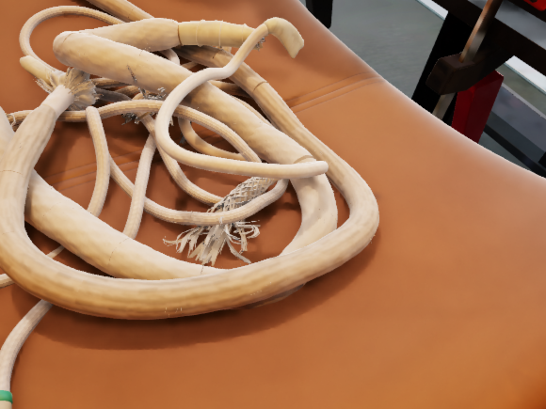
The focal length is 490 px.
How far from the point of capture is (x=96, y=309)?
7.04 inches

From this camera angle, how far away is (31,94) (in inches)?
11.47

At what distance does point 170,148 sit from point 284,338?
9.2 centimetres

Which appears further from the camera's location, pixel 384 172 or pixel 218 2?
pixel 218 2

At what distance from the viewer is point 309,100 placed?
1.104 ft

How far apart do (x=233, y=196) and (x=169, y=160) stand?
0.146ft

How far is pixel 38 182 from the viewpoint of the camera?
9.11 inches

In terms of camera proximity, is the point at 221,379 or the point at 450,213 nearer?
the point at 221,379

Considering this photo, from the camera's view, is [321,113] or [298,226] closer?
[298,226]

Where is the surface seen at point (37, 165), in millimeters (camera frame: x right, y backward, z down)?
(-123, -259, -21)

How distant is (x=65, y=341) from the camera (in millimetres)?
192

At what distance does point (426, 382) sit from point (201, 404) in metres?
0.082

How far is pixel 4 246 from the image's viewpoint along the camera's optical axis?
0.606ft

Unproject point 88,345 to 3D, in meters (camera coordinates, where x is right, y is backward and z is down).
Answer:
(-0.071, -0.191, 0.055)

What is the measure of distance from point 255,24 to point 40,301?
0.860 ft

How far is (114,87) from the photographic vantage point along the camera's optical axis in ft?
1.014

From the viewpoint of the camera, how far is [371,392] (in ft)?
0.577
